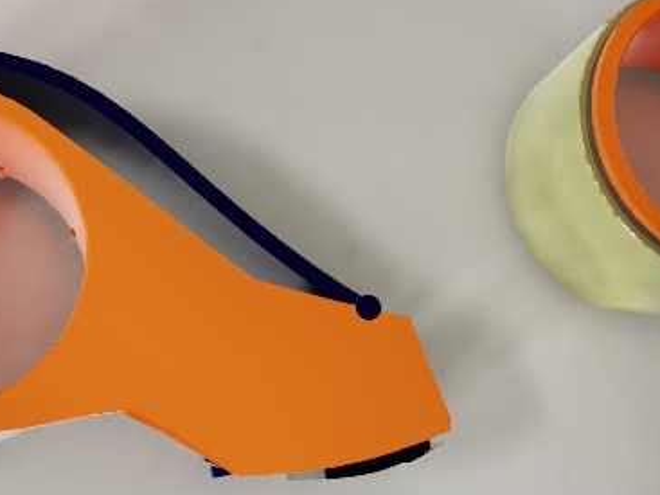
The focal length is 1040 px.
A string stretched from pixel column 365, row 445 to pixel column 552, row 200 would measure 97 mm.
Seen from the camera, pixel column 630, row 299 lies at a depth of 304 mm.
The estimated depth of pixel column 552, row 200 from the camera is 294 mm.
Pixel column 191, row 315 is at a depth of 234 mm.
The z-distance from the camera to pixel column 365, row 445 is 237 mm.
